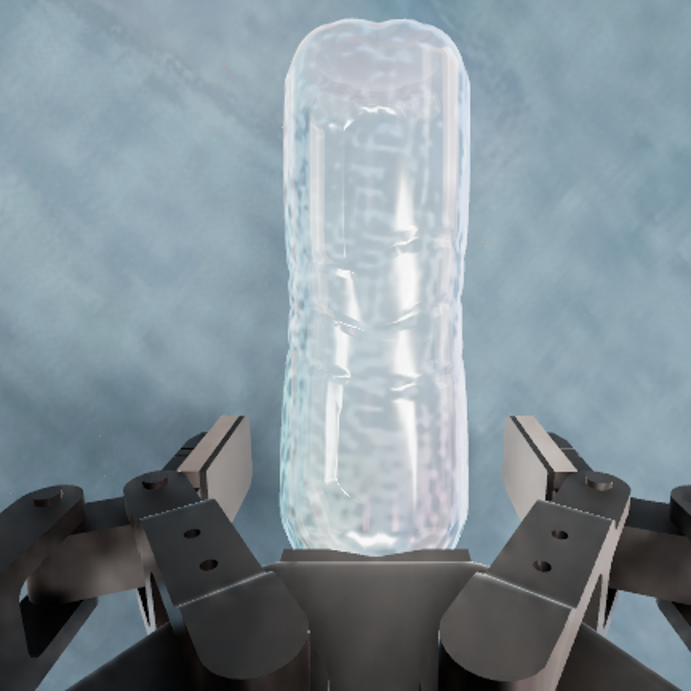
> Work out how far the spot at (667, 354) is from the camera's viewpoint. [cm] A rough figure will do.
18 centimeters
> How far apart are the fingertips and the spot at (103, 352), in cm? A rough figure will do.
10 centimeters
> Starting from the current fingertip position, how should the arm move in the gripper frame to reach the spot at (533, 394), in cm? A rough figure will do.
5 centimeters to the right; 1 centimeter up; 3 centimeters forward
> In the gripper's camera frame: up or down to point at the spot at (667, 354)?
Up
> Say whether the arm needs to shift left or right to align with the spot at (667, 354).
Right
